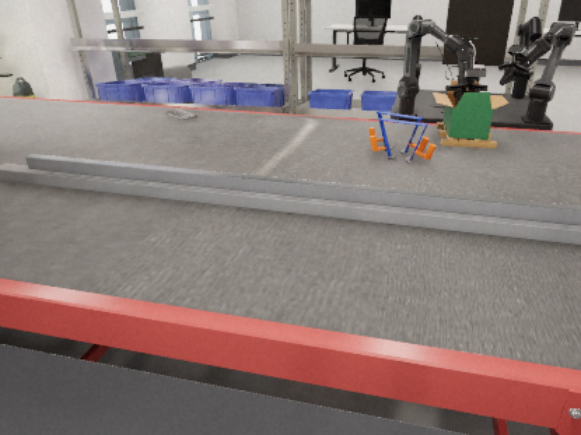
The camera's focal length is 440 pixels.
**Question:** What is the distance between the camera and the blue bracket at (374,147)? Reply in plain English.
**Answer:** Around 1.51m.

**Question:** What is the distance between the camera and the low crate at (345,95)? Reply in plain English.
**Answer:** Around 3.61m.

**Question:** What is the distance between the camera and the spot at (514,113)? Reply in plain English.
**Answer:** Around 2.07m.

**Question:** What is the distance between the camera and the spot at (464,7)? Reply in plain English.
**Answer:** Around 2.02m.

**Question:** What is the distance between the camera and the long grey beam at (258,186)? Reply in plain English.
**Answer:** Around 1.17m.

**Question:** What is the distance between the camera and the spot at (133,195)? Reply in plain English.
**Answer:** Around 1.28m.

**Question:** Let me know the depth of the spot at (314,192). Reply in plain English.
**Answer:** It's 1.13m away.

